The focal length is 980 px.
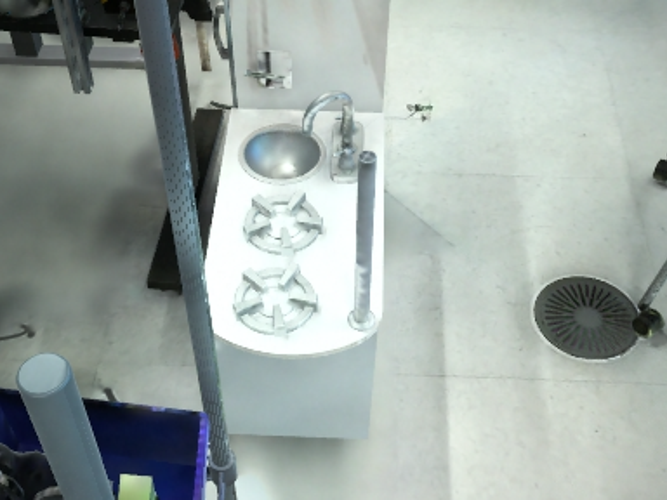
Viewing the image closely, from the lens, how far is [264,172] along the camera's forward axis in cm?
186.9

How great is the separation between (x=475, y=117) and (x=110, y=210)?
97.0cm

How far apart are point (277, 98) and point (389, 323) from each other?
1.834 feet

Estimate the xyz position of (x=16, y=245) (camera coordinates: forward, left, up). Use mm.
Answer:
(2271, 736, 10)

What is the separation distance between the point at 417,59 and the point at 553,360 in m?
1.039

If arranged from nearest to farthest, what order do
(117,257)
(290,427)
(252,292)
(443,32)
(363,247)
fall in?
(363,247)
(252,292)
(290,427)
(117,257)
(443,32)

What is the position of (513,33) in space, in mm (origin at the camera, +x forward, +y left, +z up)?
(2822, -515, 620)

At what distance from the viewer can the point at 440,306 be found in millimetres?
2163

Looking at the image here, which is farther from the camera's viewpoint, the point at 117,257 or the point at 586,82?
the point at 586,82

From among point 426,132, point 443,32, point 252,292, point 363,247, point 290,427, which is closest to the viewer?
point 363,247

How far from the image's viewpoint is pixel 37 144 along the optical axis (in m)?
2.499

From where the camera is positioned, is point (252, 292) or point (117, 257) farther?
point (117, 257)

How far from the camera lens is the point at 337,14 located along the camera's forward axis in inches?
68.92

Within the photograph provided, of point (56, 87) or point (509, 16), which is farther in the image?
point (509, 16)

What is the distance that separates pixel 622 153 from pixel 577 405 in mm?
783

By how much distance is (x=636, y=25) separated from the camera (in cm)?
285.3

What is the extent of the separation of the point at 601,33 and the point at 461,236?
36.16 inches

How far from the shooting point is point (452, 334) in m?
2.113

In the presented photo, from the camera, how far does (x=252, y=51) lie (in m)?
1.818

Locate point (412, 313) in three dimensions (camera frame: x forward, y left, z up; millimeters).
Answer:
(2149, -173, -139)

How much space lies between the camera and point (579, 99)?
2.630 metres

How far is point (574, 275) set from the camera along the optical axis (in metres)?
2.225

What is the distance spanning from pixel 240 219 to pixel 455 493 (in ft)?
2.182
